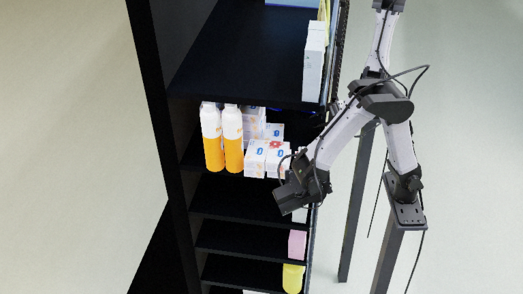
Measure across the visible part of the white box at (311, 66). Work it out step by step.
Actual span ~ 15.7 cm
Edges: (309, 101), (314, 40)
Apparent span = sqrt((314 - 309)**2 + (101 - 40)**2) = 61 px
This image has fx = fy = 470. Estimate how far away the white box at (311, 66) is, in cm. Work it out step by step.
Distance = focal length * actual span / apparent span = 470 * 15.7 / 61 = 121.0 cm
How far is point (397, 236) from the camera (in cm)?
139.6
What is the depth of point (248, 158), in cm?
135.3
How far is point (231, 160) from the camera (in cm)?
137.6
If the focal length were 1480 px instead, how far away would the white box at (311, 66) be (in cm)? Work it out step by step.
Distance = focal length * actual span / apparent span = 1480 * 15.7 / 61 = 380.9 cm
